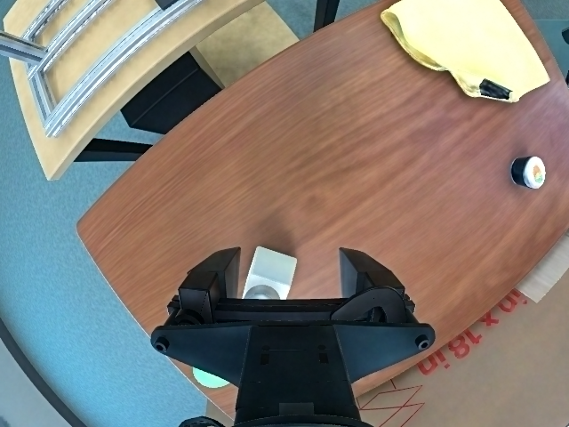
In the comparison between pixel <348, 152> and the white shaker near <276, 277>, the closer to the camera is the white shaker near <276, 277>.
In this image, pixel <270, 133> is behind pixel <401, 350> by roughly 13.8 centimetres.
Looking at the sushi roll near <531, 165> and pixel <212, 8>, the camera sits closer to the sushi roll near <531, 165>.
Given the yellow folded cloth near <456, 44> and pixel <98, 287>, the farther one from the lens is pixel <98, 287>.
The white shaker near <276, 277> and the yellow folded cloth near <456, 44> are 25.5 centimetres apart.
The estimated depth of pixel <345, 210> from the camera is 22.9 centimetres.
